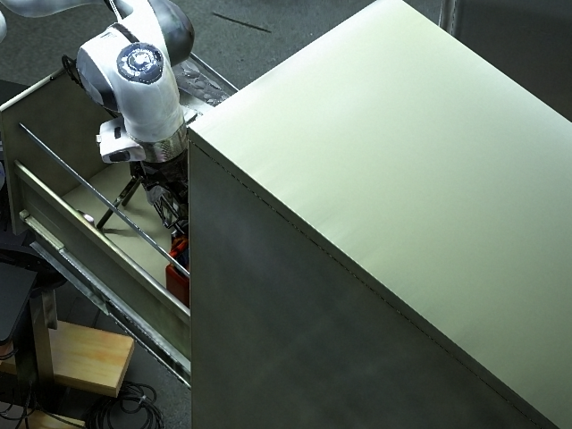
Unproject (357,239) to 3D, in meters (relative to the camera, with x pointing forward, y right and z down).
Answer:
(2.545, 0.091, 0.031)

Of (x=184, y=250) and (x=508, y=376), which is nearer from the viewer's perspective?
(x=508, y=376)

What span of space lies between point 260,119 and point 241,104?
0.037m

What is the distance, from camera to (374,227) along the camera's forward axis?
100.72 inches

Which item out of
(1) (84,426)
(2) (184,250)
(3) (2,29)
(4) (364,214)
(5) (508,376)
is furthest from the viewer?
(1) (84,426)

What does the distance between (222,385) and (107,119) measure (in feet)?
1.868

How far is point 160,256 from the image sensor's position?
331.8cm

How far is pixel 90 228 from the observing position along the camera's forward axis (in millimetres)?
3148

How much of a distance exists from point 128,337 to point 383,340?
6.094 feet

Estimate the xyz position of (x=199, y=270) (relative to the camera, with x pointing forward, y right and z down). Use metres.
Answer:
(2.870, -0.122, 0.079)

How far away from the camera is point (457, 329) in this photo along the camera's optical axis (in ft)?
8.062

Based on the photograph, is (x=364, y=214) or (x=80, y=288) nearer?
(x=364, y=214)

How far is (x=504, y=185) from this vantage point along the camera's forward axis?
2609 mm

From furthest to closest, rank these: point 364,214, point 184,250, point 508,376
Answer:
1. point 184,250
2. point 364,214
3. point 508,376

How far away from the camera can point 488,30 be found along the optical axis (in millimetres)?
3265

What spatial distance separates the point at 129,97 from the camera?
112.82 inches

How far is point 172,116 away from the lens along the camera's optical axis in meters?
2.917

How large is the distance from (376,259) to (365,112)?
25.1cm

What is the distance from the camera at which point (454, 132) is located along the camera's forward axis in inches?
104.98

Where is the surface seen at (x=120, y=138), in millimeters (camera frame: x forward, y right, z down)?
(2962, -243, -111)

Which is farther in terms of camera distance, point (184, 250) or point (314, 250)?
point (184, 250)

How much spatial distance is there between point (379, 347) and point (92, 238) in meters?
0.720

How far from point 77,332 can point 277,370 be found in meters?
1.581
